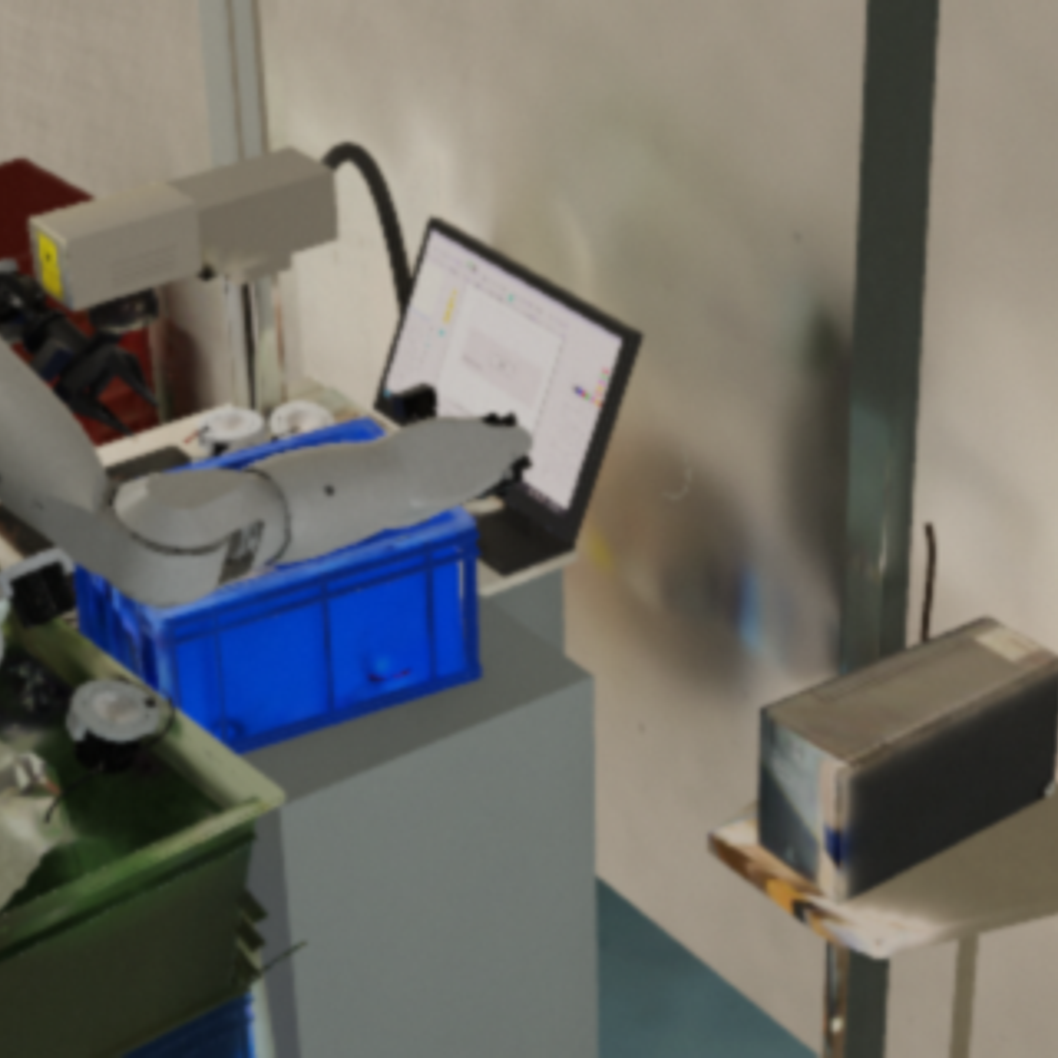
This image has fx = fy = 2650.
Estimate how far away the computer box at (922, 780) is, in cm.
286.2
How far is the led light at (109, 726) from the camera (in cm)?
261.5
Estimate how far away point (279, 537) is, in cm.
250.1
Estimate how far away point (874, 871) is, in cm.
281.9
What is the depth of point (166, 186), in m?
3.306
